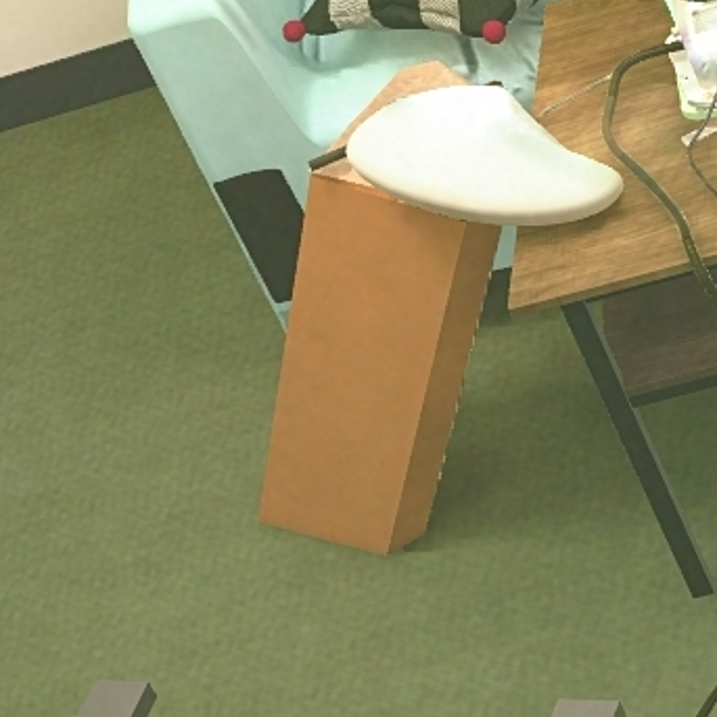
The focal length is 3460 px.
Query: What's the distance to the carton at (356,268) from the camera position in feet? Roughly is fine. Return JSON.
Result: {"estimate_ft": 15}
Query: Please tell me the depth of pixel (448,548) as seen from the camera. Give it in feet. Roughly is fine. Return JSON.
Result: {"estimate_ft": 16}
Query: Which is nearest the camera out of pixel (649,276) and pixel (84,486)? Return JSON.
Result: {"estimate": "pixel (649,276)"}
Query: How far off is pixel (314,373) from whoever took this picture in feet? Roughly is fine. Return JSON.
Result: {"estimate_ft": 16}
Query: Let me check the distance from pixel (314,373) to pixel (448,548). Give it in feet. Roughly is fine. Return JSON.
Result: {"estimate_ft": 1}
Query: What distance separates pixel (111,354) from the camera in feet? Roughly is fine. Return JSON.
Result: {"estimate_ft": 18}
